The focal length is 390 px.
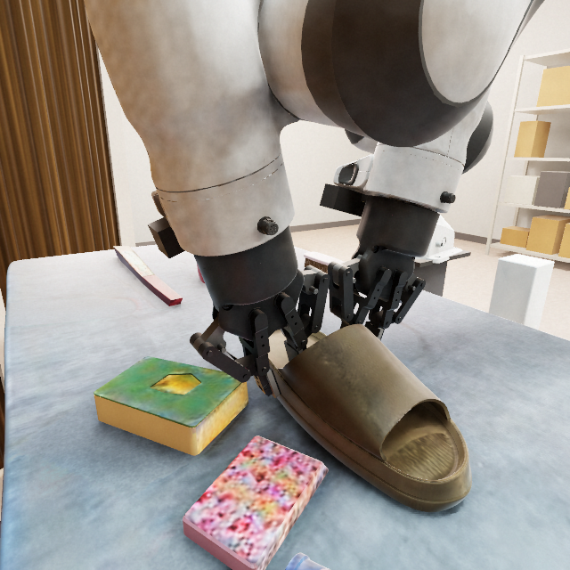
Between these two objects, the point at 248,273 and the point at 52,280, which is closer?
the point at 248,273

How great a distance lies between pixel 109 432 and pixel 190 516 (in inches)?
5.39

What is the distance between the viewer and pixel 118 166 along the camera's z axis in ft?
4.71

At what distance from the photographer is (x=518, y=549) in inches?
10.01

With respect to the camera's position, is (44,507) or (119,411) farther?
(119,411)

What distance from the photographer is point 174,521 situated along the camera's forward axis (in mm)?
270

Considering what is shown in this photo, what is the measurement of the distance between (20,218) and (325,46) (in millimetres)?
1207

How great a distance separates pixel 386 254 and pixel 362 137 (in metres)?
0.14

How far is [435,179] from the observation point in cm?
36.2

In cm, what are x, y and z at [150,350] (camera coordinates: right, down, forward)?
(-17.0, 8.3, 50.2)

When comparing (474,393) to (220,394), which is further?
(474,393)

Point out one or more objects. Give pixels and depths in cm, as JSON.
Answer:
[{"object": "pink patterned sponge", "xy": [248, 495], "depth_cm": 27.5}, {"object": "dark brown sandal", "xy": [415, 454], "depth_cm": 30.7}, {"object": "red folding fan", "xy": [169, 297], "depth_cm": 64.5}]

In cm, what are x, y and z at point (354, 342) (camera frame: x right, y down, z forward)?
(6.2, 5.2, 35.4)

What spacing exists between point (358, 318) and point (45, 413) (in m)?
0.32

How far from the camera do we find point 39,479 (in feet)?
0.99

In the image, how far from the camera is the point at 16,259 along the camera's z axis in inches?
43.61

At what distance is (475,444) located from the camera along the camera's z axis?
34.6cm

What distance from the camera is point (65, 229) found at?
1259 millimetres
